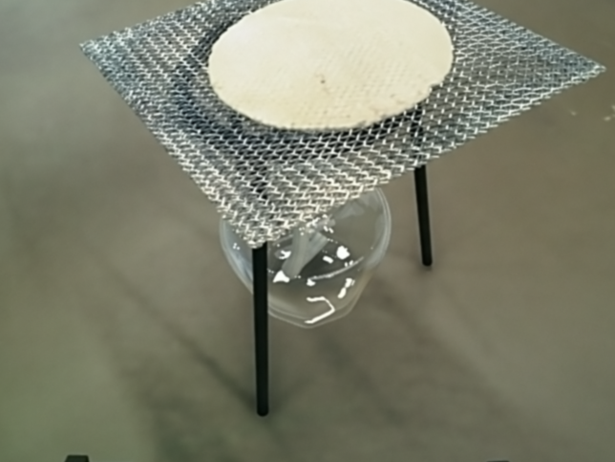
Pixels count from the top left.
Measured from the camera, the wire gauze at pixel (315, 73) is 17.2 cm away.
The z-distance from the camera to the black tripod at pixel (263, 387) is 22.5 cm.
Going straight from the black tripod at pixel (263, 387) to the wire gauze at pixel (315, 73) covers 12.7 cm.
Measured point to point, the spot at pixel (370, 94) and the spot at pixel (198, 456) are 16.2 cm apart.
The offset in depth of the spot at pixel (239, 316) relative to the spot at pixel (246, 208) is 14.0 cm.
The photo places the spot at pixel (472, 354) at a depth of 25.3 cm.
